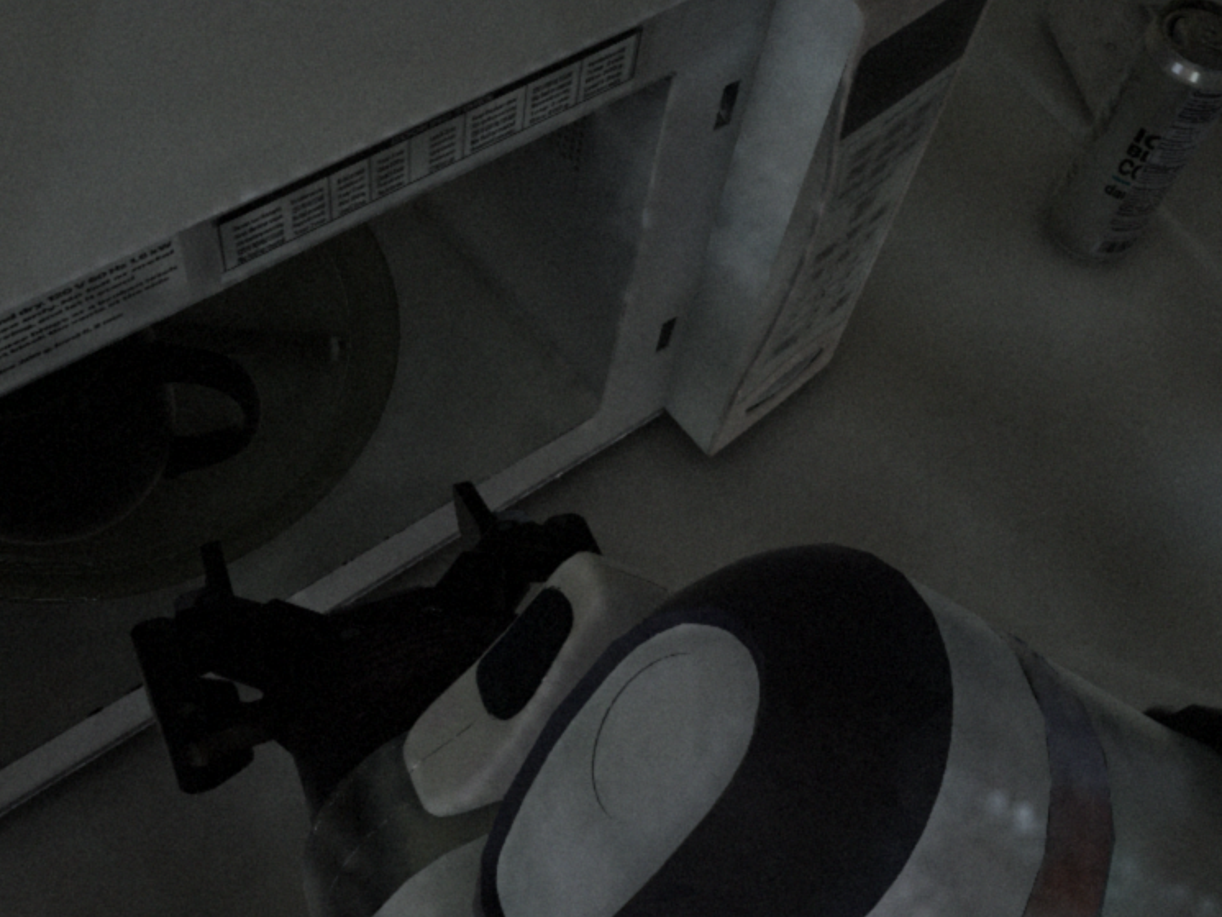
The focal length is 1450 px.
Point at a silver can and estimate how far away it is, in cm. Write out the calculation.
Position in the image: (1167, 74)
Edge pixels: (1105, 101), (1192, 159)
Size in the image = √((1192 - 1105)² + (159 - 101)²) = 105 px
Real size ≈ 5.7 cm
Depth = focal length · real size / size in the image = 1450 · 5.7 / 105 = 78.7 cm
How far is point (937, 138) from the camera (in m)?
0.901
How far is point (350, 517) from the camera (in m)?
0.651
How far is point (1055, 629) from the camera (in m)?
0.738
